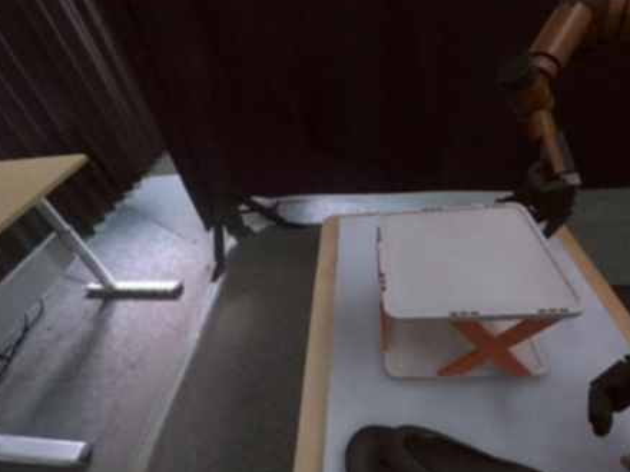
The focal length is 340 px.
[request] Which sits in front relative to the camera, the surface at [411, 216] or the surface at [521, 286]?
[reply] surface at [521, 286]
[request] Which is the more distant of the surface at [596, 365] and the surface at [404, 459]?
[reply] surface at [596, 365]
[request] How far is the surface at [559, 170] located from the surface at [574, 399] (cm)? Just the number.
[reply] 40.4
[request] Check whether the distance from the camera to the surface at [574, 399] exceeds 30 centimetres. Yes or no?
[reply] Yes
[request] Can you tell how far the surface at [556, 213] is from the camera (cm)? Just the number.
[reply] 64.6
